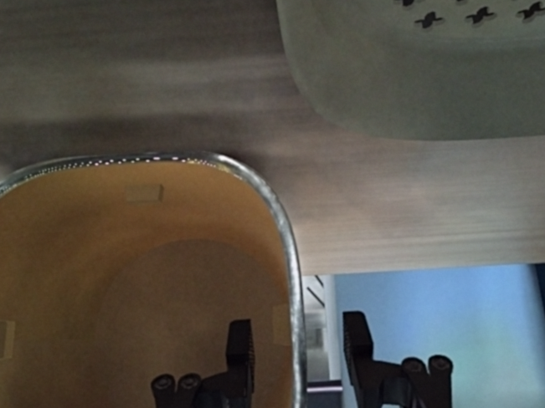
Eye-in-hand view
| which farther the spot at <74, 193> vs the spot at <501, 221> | The spot at <501, 221> |
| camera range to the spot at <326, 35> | 108 mm |
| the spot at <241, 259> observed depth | 314 mm |
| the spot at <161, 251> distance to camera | 318 mm |
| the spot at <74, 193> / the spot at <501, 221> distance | 275 mm |
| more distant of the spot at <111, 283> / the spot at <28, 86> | The spot at <111, 283> |
